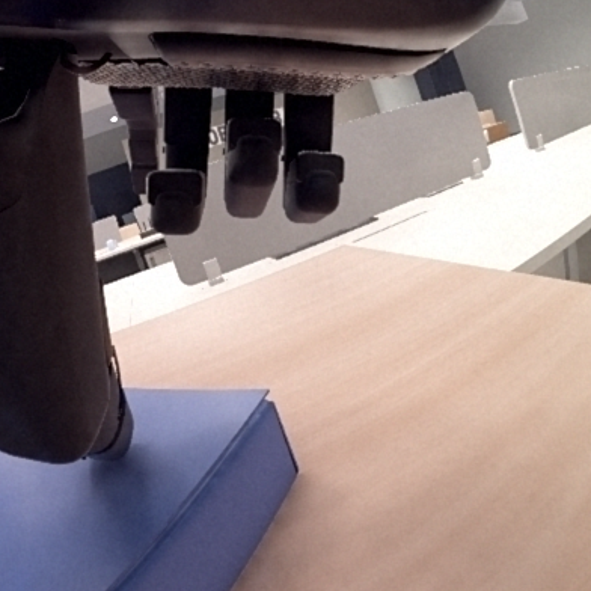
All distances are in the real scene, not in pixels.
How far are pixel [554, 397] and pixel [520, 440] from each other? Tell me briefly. They're about 2.6 cm apart.
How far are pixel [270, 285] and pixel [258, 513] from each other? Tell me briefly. They're about 30.3 cm apart.
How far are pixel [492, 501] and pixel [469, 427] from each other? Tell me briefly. They're about 3.8 cm apart.
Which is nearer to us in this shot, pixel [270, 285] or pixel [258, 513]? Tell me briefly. Pixel [258, 513] is nearer the lens.
